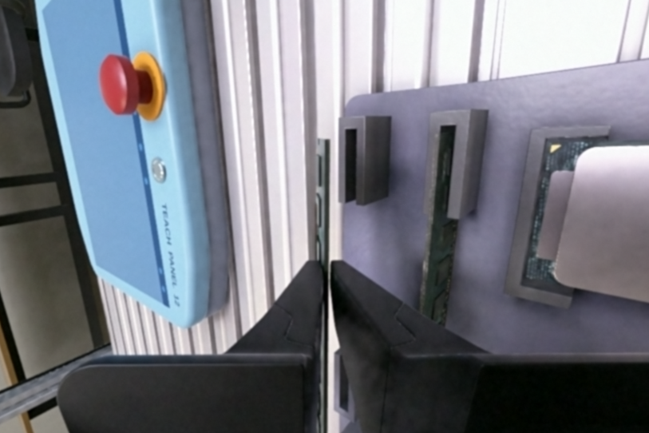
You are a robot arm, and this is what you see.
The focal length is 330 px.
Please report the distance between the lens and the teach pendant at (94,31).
242 millimeters.
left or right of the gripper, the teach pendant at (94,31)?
Left.
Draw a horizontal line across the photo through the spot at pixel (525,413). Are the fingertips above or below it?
Above.
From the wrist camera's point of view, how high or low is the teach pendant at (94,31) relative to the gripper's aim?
Up 95 millimeters.
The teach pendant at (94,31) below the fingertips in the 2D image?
No.
